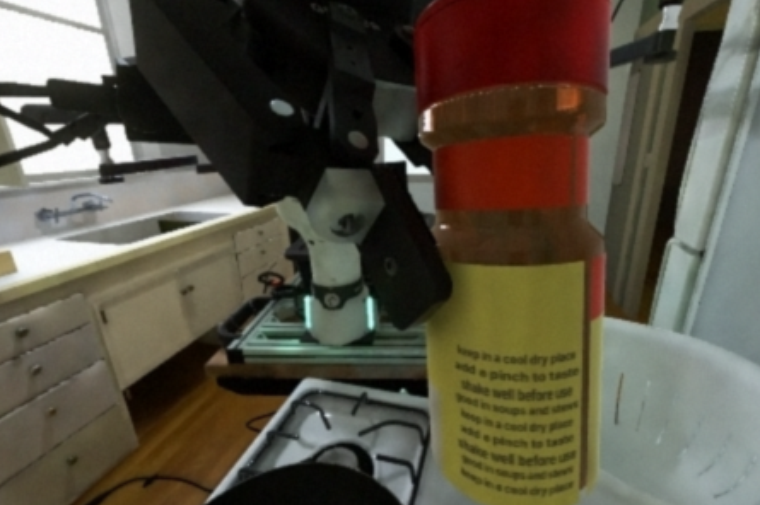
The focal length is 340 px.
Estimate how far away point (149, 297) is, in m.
1.56
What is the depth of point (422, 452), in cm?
46.9
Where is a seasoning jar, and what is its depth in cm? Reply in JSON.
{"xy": [545, 330], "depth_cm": 6.8}
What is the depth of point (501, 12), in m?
0.06
